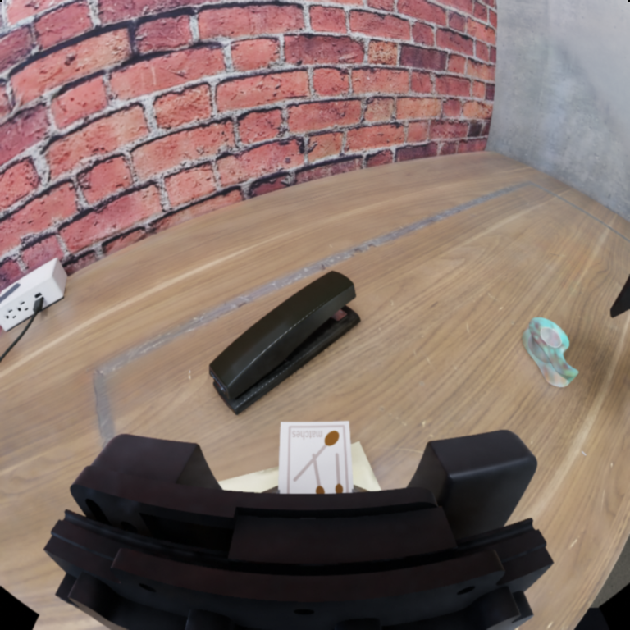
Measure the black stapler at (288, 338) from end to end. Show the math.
Real size ≈ 14.9 cm
Edges: (217, 392), (355, 288)
Size in the image = sqrt((355 - 217)^2 + (392 - 288)^2) = 173 px
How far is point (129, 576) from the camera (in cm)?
2.3
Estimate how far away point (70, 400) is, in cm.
24.6
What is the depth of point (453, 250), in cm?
40.4
